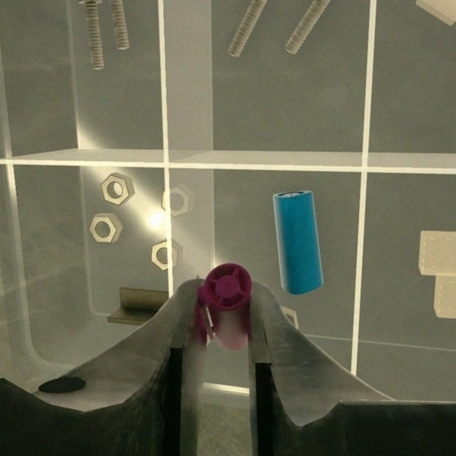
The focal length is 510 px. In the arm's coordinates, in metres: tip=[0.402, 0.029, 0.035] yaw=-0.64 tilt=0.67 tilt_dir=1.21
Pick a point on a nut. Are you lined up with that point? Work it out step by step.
Nut: pixel (126, 185)
Spot straight below the gripper: (249, 250)
Error right in the picture ≈ -0.041 m
Error up in the picture ≈ 0.021 m
Picture right, in the arm's axes = (cos(yaw), sin(yaw)) = (cos(-0.64), sin(-0.64)) = (0.802, -0.597)
Picture up, in the arm's axes = (-sin(yaw), cos(yaw)) = (0.597, 0.802)
Move = error right × picture right + error up × picture up = -0.041 × (0.802, -0.597) + 0.021 × (0.597, 0.802) = (-0.020, 0.041) m
New position = tip + move = (0.402, 0.029) + (-0.020, 0.041) = (0.382, 0.070) m
Distance to move = √((-0.020)² + 0.041²) = 0.046 m
Lined up (within 0.02 m)? 0.046 ≥ 0.02, so no
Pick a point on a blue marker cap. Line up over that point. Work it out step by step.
Blue marker cap: pixel (291, 252)
Spot straight below the gripper: (249, 250)
Error right in the picture ≈ 0.015 m
Error up in the picture ≈ 0.003 m
Picture right, in the arm's axes = (cos(yaw), sin(yaw)) = (cos(-0.64), sin(-0.64)) = (0.802, -0.597)
Picture up, in the arm's axes = (-sin(yaw), cos(yaw)) = (0.597, 0.802)
Move = error right × picture right + error up × picture up = 0.015 × (0.802, -0.597) + 0.003 × (0.597, 0.802) = (0.014, -0.007) m
New position = tip + move = (0.402, 0.029) + (0.014, -0.007) = (0.416, 0.022) m
Distance to move = √(0.014² + (-0.007)²) = 0.016 m
Lined up to begin with (within 0.02 m)? 0.016 < 0.02, so yes
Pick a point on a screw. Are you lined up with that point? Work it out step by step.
Screw: pixel (298, 37)
Spot straight below the gripper: (249, 250)
Error right in the picture ≈ 0.015 m
Error up in the picture ≈ 0.065 m
Picture right, in the arm's axes = (cos(yaw), sin(yaw)) = (cos(-0.64), sin(-0.64)) = (0.802, -0.597)
Picture up, in the arm's axes = (-sin(yaw), cos(yaw)) = (0.597, 0.802)
Move = error right × picture right + error up × picture up = 0.015 × (0.802, -0.597) + 0.065 × (0.597, 0.802) = (0.051, 0.043) m
New position = tip + move = (0.402, 0.029) + (0.051, 0.043) = (0.453, 0.072) m
Distance to move = √(0.051² + 0.043²) = 0.067 m
Lined up (within 0.02 m)? 0.067 ≥ 0.02, so no
